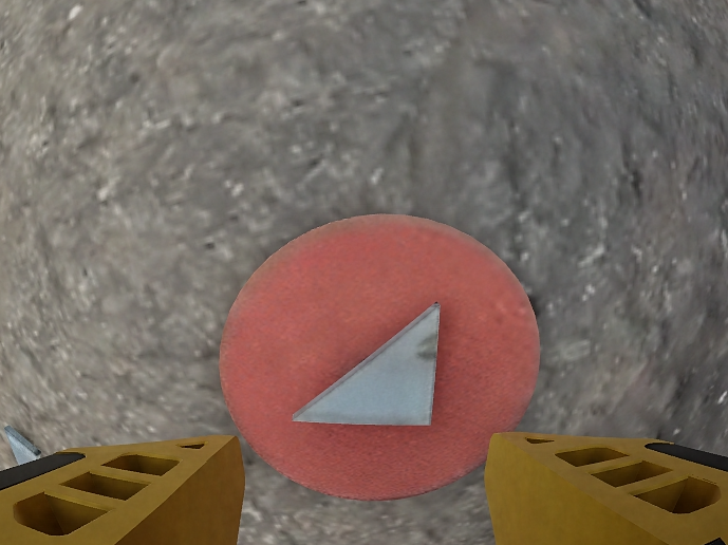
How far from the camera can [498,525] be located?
7.3 centimetres

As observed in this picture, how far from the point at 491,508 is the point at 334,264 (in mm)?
65

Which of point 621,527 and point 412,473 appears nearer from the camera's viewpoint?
point 621,527

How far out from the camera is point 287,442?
0.334 ft

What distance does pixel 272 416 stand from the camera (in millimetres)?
100

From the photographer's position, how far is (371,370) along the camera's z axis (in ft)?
0.306

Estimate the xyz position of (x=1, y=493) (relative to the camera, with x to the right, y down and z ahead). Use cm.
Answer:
(-4.3, 2.7, 3.1)

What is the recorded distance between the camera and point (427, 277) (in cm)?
9.2

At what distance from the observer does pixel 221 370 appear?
97mm

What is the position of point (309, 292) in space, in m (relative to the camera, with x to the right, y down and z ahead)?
(-0.012, 0.004, 0.092)

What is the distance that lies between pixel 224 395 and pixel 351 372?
33 mm

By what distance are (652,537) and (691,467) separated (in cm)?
2.3

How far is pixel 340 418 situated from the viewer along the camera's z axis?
0.096m

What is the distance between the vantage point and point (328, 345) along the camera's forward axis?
0.313 feet

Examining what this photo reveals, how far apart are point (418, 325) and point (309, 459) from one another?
48mm

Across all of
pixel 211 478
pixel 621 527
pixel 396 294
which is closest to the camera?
pixel 621 527

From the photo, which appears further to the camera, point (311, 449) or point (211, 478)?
point (311, 449)
